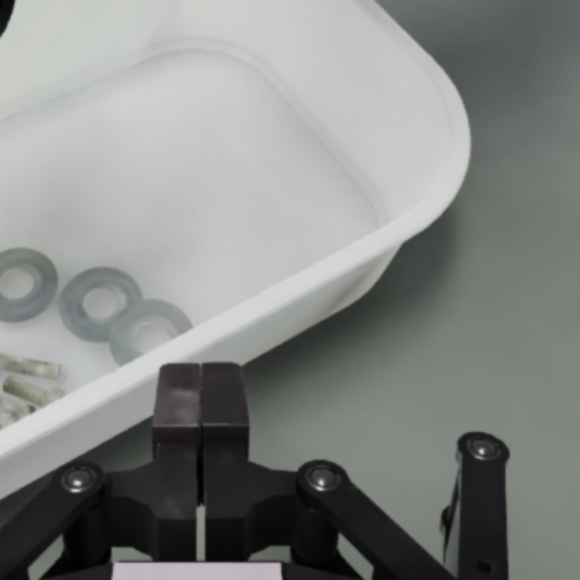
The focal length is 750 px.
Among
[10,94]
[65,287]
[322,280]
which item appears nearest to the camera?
[322,280]

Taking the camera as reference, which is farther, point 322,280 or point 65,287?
point 65,287

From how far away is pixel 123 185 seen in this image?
0.930 feet

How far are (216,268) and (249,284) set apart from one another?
0.01 meters

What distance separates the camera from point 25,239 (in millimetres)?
267

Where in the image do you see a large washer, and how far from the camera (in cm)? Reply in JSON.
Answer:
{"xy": [10, 309], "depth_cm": 24.8}

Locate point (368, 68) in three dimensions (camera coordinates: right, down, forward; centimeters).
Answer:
(2.7, -7.7, 26.4)

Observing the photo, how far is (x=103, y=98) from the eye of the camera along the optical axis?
0.30 m

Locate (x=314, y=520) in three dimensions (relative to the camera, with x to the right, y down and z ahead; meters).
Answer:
(0.003, 0.033, 0.111)

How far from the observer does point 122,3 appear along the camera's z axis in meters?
0.29

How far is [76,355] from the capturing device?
0.25 meters

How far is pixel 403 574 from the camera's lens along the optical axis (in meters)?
0.10

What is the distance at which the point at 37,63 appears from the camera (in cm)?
28.3

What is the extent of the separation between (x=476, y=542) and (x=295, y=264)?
17.9cm

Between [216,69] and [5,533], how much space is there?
254 mm

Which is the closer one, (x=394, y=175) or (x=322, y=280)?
(x=322, y=280)

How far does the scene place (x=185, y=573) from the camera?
0.297 ft

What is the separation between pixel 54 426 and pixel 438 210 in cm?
11.9
